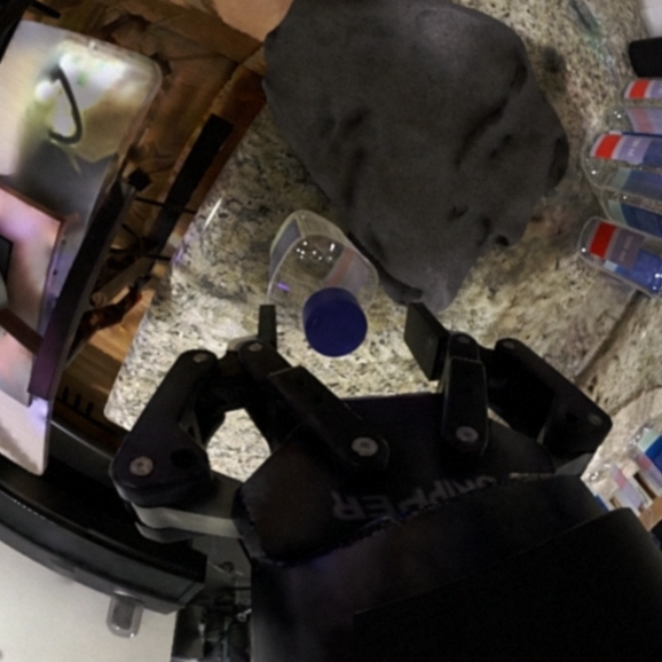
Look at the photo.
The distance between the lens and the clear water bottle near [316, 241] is 190 millimeters.
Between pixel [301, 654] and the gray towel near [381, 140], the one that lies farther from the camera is the gray towel near [381, 140].
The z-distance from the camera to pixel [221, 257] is 313 millimeters.
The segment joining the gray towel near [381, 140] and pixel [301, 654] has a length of 288 millimeters.
